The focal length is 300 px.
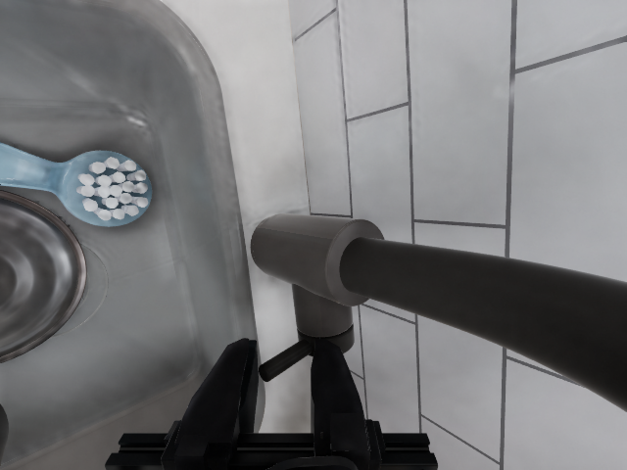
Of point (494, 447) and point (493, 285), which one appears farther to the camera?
point (494, 447)

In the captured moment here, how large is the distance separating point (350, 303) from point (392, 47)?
0.106 m

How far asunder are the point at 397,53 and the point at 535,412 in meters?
0.146

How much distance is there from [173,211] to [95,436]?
139 mm

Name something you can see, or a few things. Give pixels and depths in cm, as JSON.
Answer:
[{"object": "tap lever", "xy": [289, 357], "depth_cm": 13.5}, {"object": "blue brush", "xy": [93, 190], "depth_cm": 15.0}]

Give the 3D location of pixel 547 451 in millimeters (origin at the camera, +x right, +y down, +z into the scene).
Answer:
(84, 78, 109)

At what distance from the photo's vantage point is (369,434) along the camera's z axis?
9.6cm

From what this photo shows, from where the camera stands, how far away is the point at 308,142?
0.178 metres

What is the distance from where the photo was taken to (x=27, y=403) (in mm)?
164

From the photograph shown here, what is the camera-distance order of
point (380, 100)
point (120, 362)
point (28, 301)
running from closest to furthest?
point (380, 100) < point (28, 301) < point (120, 362)

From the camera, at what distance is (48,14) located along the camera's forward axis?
11.2 centimetres

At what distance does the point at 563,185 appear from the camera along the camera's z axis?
0.090 meters

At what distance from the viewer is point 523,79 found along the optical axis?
93 millimetres

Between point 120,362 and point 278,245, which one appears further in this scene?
point 120,362

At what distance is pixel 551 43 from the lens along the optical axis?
0.282 ft

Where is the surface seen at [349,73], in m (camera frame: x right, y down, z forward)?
(0.017, -0.077, 0.144)

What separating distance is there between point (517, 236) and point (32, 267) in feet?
0.716

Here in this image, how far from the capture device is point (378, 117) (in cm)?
13.6
